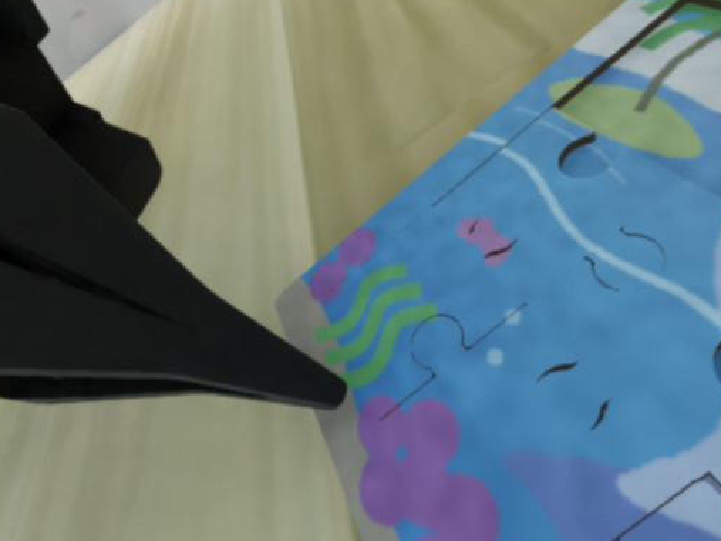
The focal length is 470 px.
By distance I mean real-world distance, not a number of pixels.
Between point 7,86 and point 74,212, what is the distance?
57 mm

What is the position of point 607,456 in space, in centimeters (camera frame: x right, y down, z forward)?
(3.9, 2.9, 7.2)

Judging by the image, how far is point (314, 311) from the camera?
12.7cm

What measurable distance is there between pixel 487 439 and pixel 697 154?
71mm

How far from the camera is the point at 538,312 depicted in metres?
0.091

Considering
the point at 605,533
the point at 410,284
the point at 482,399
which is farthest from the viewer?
the point at 410,284

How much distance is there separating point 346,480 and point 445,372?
0.098 ft

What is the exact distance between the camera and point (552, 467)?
76 mm

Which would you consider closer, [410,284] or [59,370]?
[59,370]

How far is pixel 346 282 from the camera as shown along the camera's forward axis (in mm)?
126

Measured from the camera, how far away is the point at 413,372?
100mm

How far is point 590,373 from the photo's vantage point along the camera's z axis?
8.0cm

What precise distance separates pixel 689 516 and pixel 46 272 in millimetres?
114

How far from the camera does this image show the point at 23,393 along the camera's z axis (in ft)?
0.366

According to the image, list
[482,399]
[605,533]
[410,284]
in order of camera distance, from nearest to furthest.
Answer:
[605,533] < [482,399] < [410,284]

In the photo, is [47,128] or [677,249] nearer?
[677,249]

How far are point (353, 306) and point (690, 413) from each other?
7.4 centimetres

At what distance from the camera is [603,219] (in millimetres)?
93

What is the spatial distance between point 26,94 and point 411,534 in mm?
131

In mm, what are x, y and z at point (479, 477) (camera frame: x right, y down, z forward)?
(21, 36, 82)

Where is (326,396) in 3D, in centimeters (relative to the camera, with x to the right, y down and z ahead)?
(-0.6, 2.5, 9.4)

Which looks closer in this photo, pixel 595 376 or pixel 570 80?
pixel 595 376

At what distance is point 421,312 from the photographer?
107mm
